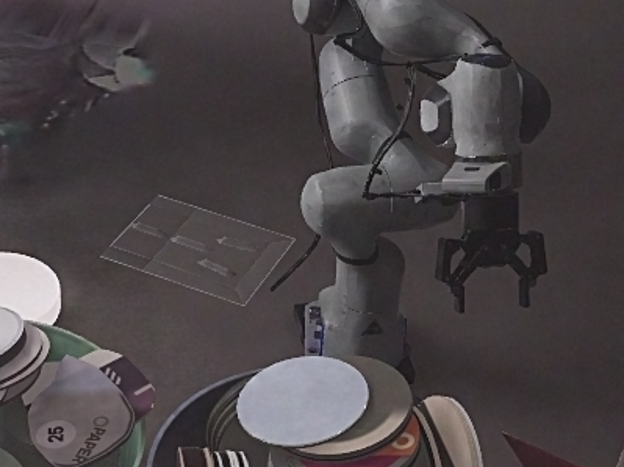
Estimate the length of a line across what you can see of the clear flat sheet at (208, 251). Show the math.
Physical span ≈ 30.2 cm
Endpoints: (128, 225), (270, 272)
Span in the image = √((270 - 128)² + (272 - 225)²) = 150 px
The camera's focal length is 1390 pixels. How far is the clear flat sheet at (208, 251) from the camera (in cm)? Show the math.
Depth = focal length · physical span / span in the image = 1390 · 30.2 / 150 = 279.9 cm
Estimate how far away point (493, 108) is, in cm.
181.4
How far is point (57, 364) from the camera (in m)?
2.05
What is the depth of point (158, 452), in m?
1.92
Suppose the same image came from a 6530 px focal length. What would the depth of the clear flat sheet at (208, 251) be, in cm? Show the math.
Depth = focal length · physical span / span in the image = 6530 · 30.2 / 150 = 1314.7 cm
